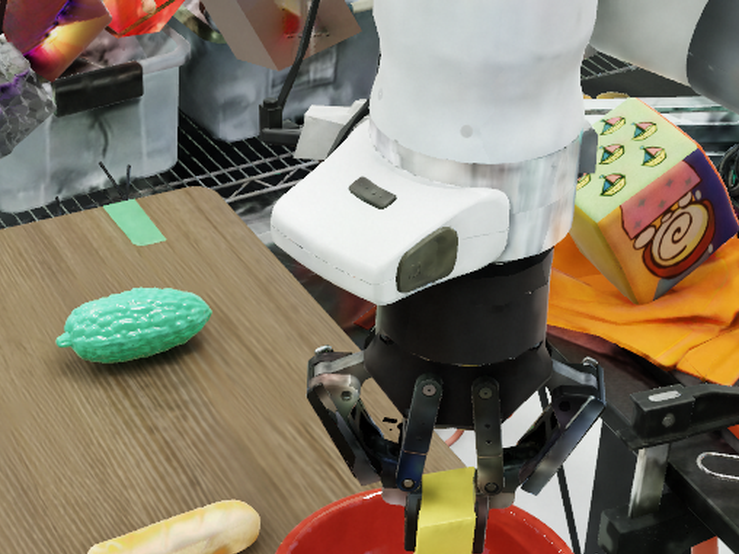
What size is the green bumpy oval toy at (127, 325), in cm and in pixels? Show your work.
Real span ≈ 9.4 cm
Edges: (60, 347), (205, 302)
Span in pixels = √((205 - 60)² + (347 - 302)²) = 152 px
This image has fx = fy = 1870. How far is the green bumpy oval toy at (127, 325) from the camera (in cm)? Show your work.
Distance from the camera = focal length × real span / span in pixels = 1870 × 9.4 / 152 = 115.6 cm
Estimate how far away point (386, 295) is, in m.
0.725
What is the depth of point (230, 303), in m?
1.215
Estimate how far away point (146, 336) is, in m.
1.135
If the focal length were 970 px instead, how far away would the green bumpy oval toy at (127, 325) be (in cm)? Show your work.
Distance from the camera = focal length × real span / span in pixels = 970 × 9.4 / 152 = 60.0 cm
